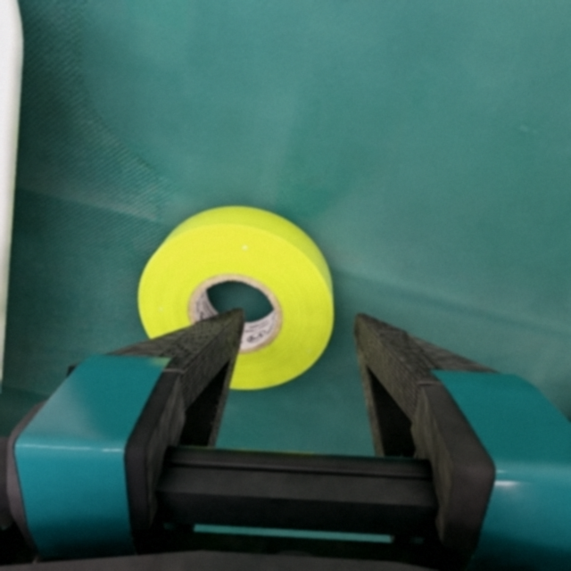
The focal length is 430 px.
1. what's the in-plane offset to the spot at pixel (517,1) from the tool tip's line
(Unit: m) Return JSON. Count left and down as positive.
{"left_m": -0.062, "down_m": -0.102}
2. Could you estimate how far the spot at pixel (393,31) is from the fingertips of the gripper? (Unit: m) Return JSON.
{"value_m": 0.101}
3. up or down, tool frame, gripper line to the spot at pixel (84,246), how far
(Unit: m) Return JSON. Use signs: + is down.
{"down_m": -0.017}
